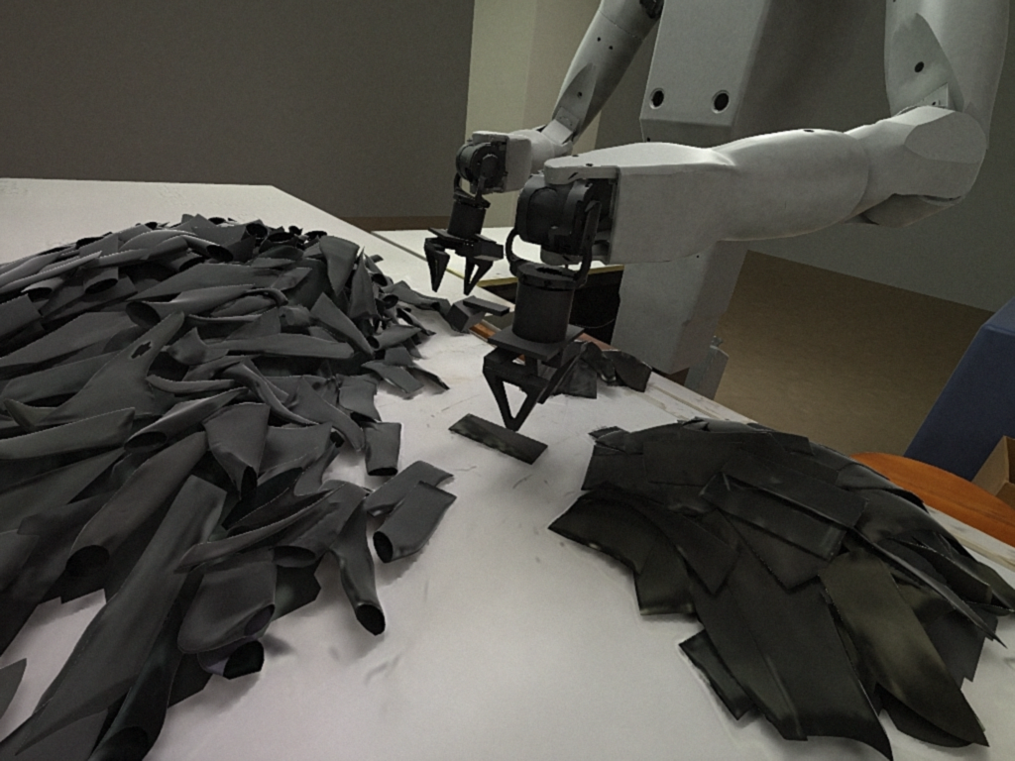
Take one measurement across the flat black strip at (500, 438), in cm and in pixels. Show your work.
Real size ~ 11.5 cm
Endpoints: (457, 421), (540, 455)
Size in pixels = sqrt((540 - 457)**2 + (455 - 421)**2) = 90 px
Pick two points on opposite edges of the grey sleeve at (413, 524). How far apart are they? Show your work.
Real size ~ 4.1 cm
Endpoints: (394, 509), (430, 537)
Size in pixels = sqrt((430 - 394)**2 + (537 - 509)**2) = 46 px
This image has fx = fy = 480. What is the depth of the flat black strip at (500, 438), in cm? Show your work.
Depth = focal length * real size / size in pixels = 480 * 11.5 / 90 = 61.3 cm
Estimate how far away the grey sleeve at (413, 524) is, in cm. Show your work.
Depth = focal length * real size / size in pixels = 480 * 4.1 / 46 = 42.8 cm
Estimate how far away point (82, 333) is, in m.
0.52
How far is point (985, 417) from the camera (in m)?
1.35
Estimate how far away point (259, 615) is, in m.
0.33
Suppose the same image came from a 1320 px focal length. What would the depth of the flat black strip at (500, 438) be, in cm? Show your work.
Depth = focal length * real size / size in pixels = 1320 * 11.5 / 90 = 168.7 cm
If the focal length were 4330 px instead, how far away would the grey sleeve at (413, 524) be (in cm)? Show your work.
Depth = focal length * real size / size in pixels = 4330 * 4.1 / 46 = 385.9 cm
